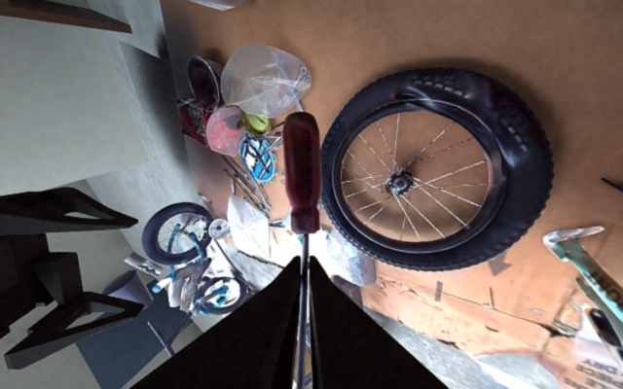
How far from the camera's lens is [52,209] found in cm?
15.9

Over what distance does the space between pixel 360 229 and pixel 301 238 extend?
34.2 centimetres

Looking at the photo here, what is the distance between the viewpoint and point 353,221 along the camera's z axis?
0.506 m

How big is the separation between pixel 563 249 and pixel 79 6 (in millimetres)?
1958

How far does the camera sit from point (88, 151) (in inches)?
46.11

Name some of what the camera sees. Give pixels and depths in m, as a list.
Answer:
- translucent plastic bag [253, 237]: 0.919 m
- small bicycle [206, 307]: 1.287 m
- red handled screwdriver [304, 169]: 0.106 m
- black bicycle wheel [500, 220]: 0.325 m

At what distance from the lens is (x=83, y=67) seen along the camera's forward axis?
99.9 cm

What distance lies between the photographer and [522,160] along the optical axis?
0.942 feet

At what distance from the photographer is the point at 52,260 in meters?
0.180

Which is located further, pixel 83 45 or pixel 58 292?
pixel 83 45

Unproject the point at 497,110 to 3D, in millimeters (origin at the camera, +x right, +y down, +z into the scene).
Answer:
(286, -129, 286)

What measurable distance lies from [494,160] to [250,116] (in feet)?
2.165

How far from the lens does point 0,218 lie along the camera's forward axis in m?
0.128

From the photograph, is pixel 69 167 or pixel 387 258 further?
pixel 69 167

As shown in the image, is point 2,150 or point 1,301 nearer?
point 1,301

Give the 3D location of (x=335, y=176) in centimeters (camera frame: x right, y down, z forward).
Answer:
(6.4, -4.8, 49.9)

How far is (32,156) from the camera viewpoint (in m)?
1.006

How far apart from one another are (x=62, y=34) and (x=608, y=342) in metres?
1.945
